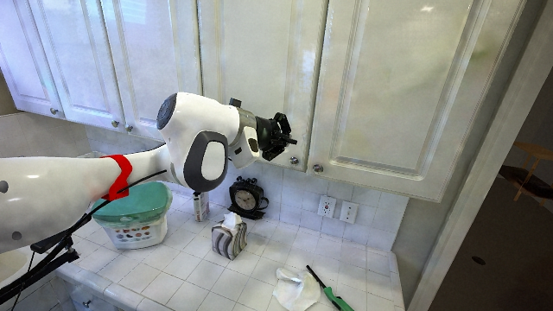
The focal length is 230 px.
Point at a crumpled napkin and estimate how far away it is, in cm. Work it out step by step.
Pixel: (289, 291)
Edge pixels: (274, 287), (320, 294)
Apparent span = sqrt((320 - 274)^2 + (294 - 287)^2) = 47 px
True span: about 17.3 cm
Depth = focal length * true span / apparent span = 230 * 17.3 / 47 = 84.7 cm
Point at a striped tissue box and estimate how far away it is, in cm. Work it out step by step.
Pixel: (223, 242)
Edge pixels: (211, 238), (246, 238)
Apparent span = 246 - 211 = 35 px
True span: about 15.4 cm
Depth = focal length * true span / apparent span = 230 * 15.4 / 35 = 101.2 cm
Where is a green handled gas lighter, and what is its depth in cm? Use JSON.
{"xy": [340, 302], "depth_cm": 81.6}
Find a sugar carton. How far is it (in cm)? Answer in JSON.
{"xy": [201, 202], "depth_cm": 115.9}
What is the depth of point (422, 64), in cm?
52.2
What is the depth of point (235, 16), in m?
0.63
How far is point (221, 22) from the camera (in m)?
0.65
